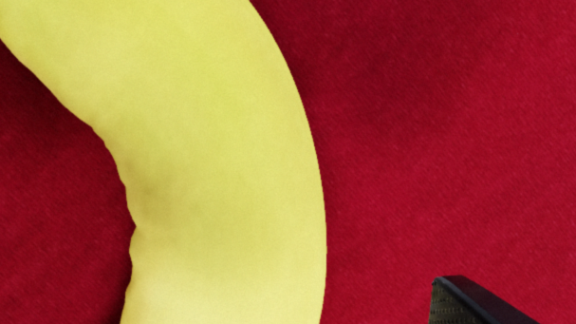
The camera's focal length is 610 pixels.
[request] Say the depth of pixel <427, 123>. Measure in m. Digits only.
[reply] 0.185
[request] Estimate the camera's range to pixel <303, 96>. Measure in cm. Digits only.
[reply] 17.9
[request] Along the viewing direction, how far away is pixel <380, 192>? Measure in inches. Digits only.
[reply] 7.3
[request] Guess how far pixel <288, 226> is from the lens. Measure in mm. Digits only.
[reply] 136
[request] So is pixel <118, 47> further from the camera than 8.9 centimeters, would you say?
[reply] Yes.
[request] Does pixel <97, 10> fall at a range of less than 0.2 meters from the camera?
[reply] Yes.
